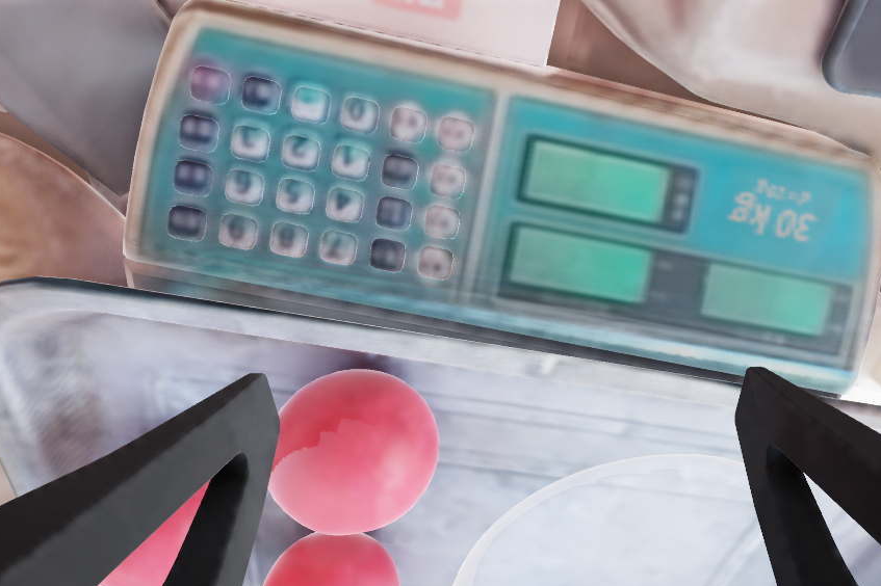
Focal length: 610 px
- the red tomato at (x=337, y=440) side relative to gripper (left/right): Left
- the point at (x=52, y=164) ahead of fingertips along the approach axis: 7 inches
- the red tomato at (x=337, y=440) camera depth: 7 inches
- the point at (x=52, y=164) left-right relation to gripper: Left
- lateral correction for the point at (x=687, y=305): Right: 3 inches
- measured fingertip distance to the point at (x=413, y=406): 4 inches
